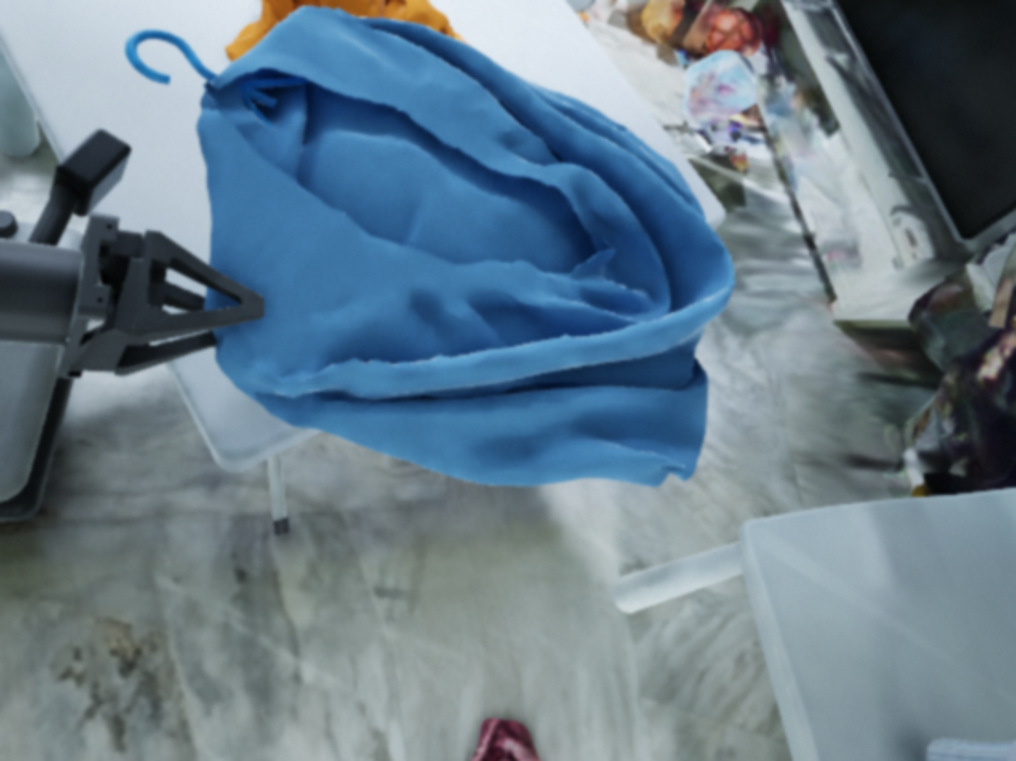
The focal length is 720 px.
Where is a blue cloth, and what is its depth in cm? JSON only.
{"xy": [462, 296], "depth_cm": 60.2}
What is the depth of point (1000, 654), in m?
1.222
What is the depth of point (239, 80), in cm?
55.6
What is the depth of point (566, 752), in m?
1.313
